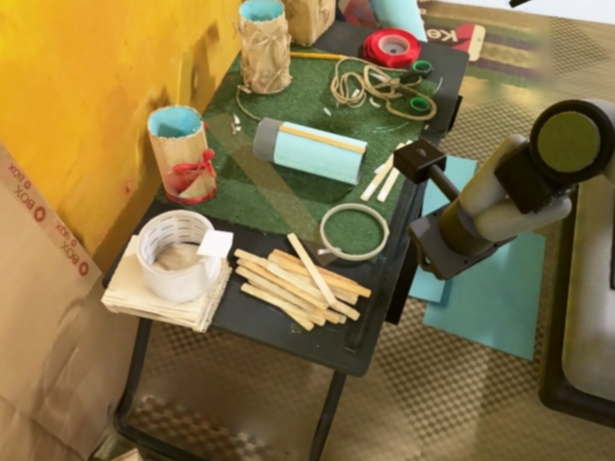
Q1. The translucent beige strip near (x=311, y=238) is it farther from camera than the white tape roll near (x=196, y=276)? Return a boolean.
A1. True

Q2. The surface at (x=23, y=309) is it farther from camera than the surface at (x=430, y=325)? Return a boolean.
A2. False

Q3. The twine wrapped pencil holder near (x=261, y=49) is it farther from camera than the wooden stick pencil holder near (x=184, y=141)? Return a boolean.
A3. True

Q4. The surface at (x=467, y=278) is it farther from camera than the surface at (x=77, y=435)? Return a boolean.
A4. True

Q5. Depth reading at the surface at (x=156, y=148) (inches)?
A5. 31.3

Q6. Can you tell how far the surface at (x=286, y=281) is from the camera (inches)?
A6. 31.4

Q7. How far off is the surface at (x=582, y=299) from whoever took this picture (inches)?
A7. 33.1

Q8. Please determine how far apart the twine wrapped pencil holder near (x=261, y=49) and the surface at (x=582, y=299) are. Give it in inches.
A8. 24.2

